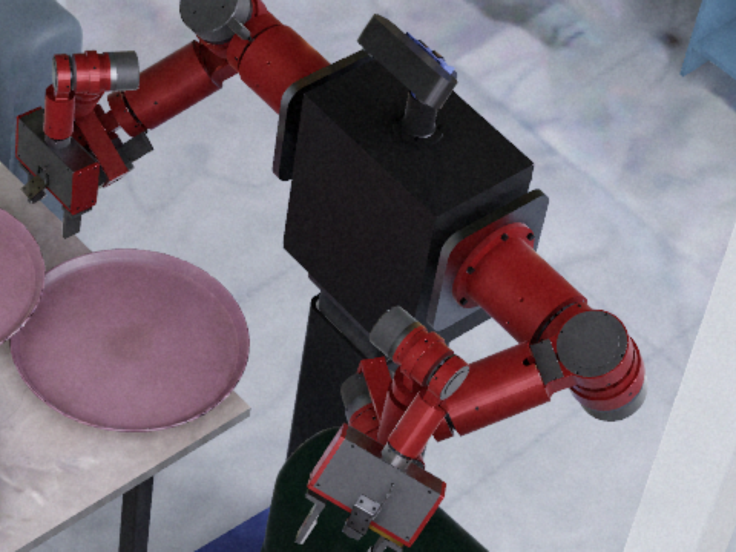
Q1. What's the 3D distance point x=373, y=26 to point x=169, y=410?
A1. roughly 0.66 m

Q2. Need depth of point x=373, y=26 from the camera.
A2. Around 3.17 m.

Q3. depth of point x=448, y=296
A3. The camera is 3.28 m from point x=448, y=296.

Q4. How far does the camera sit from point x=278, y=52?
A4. Approximately 3.46 m.

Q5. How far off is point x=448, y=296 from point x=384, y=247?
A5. Just about 0.12 m.

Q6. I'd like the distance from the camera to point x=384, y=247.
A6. It's 3.33 m away.

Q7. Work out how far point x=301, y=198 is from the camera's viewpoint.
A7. The camera is 3.45 m from point x=301, y=198.

